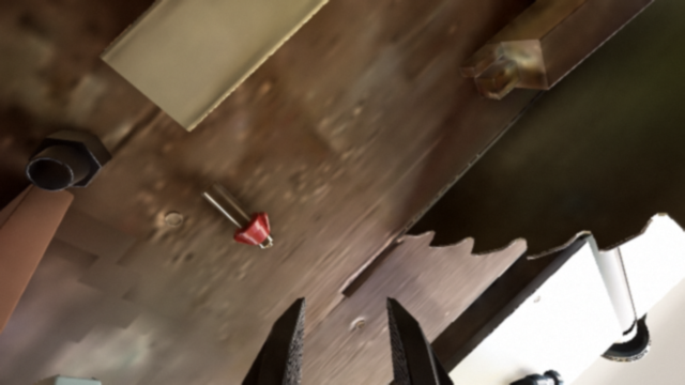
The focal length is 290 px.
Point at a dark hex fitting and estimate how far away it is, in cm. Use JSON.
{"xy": [55, 172], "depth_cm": 12.6}
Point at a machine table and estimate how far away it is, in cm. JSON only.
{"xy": [591, 321], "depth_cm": 50.6}
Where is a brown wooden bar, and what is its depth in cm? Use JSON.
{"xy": [550, 52], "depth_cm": 16.6}
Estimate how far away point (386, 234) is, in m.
0.231
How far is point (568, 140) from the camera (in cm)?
19.1
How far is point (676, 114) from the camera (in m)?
0.159
